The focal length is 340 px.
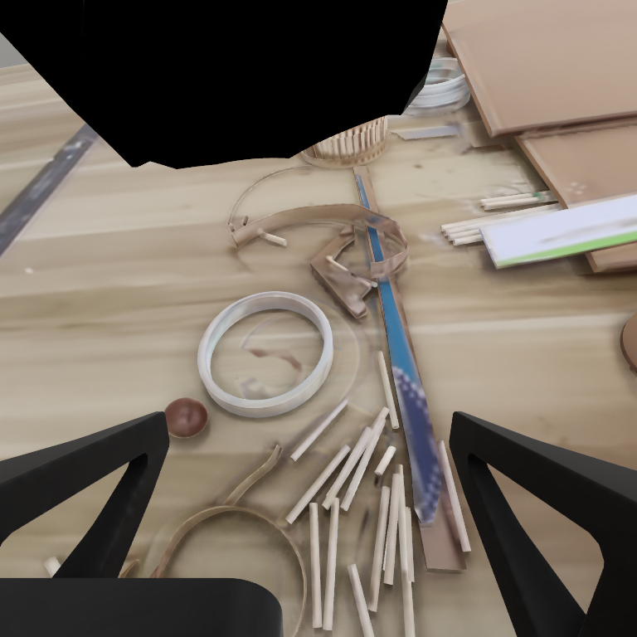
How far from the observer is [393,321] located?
0.769 feet

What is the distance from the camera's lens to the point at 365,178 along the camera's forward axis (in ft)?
1.15

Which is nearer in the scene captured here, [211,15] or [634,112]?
[211,15]

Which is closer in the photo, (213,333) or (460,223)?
(213,333)

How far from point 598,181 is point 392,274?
18.3cm

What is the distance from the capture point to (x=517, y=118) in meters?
0.33

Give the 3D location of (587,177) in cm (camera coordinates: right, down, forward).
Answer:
(21.9, -11.5, 28.0)

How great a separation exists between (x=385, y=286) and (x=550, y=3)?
54.3cm

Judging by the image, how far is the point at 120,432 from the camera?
0.303 feet

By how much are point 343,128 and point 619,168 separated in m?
0.38

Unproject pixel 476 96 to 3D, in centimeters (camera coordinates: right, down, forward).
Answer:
(16.9, -23.7, 36.7)

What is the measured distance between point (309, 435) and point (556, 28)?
0.57 metres

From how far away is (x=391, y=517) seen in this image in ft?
0.54

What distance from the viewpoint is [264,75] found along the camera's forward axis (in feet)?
0.06

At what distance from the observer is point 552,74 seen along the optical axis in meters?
0.37

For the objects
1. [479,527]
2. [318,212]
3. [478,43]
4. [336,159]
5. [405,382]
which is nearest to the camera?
[479,527]

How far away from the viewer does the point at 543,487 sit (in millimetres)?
73
